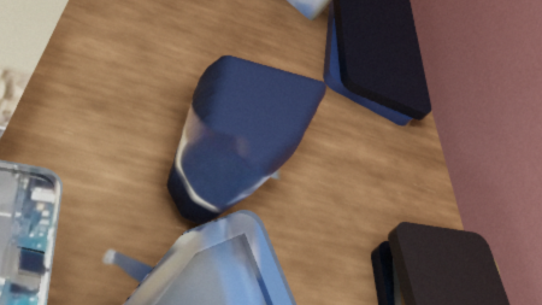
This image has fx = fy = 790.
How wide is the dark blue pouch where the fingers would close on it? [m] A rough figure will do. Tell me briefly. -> The dark blue pouch has a width of 0.06 m.
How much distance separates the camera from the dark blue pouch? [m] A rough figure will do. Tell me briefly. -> The camera sees the dark blue pouch at a depth of 0.39 m.
